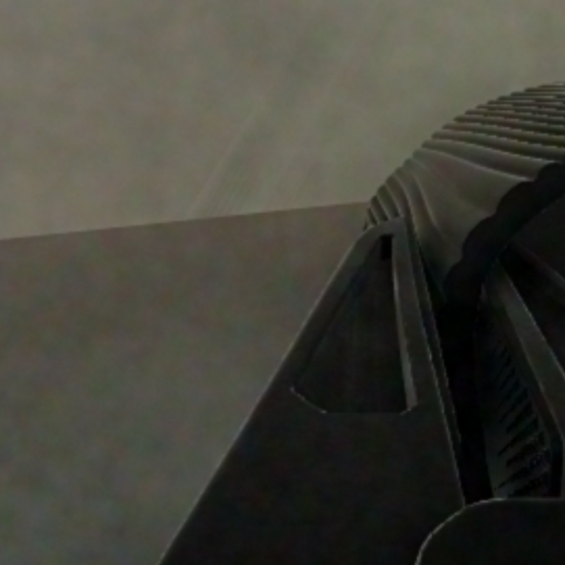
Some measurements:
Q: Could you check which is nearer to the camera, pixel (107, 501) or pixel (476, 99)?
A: Depth-wise, of pixel (107, 501) and pixel (476, 99), the nearer is pixel (107, 501).
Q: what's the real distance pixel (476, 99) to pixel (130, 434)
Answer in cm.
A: The estimated distance from pixel (130, 434) to pixel (476, 99) is 14.2 centimetres.
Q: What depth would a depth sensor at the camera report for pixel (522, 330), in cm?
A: The image puts pixel (522, 330) at a depth of 6.3 centimetres.
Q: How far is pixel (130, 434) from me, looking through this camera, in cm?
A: The distance from the camera to pixel (130, 434) is 15.0 centimetres.
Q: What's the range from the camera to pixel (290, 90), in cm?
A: Along the camera's viewing axis, pixel (290, 90) is 21.7 centimetres out.
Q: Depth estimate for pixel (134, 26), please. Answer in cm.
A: The depth of pixel (134, 26) is 20.9 centimetres.
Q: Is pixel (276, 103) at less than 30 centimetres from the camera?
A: yes
